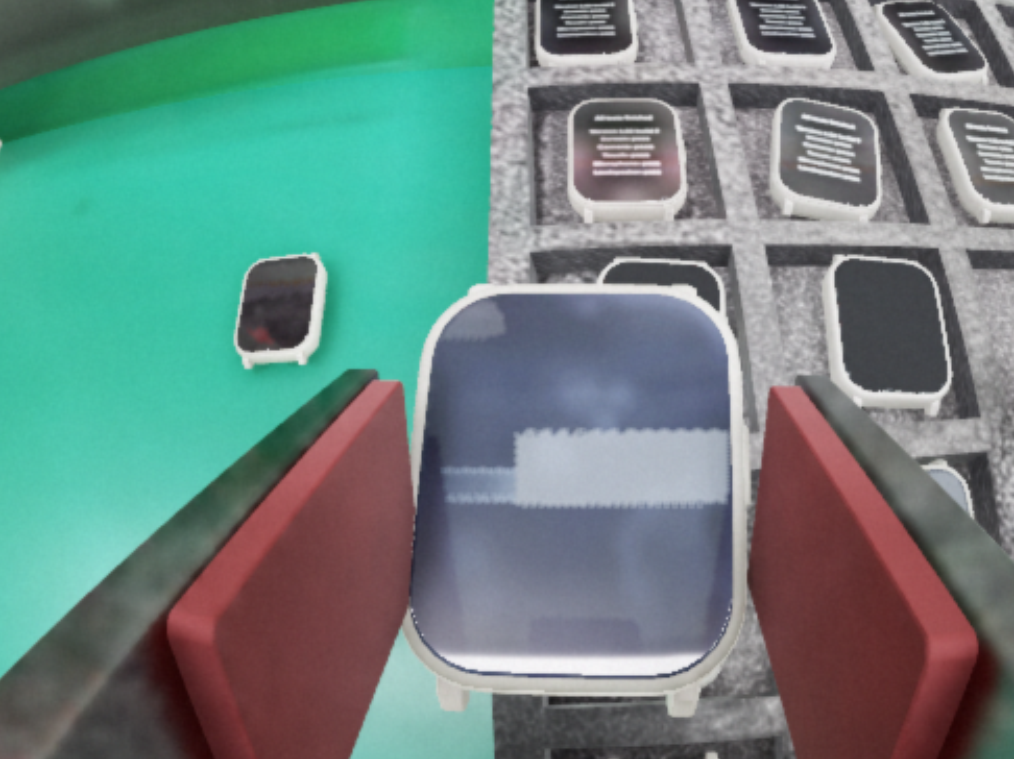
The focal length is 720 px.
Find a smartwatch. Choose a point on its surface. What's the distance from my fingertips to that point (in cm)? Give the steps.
Where the fingertips would meet: at (584, 486), depth: about 7.5 cm
Smartwatch: at (606, 441), depth: about 7.8 cm
Ahead = object depth - fingertip depth = 7.8 - 7.5 = 0.3 cm
Right of the fingertips: about 0.2 cm
Down from the fingertips: about -0.5 cm
Straight-line distance = sqrt(ahead^2 + right^2 + down^2) = sqrt(0.3^2 + 0.2^2 + (-0.5)^2) = 0.6 cm
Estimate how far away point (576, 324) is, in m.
0.083
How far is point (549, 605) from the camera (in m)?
0.073
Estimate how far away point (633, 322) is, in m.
0.083
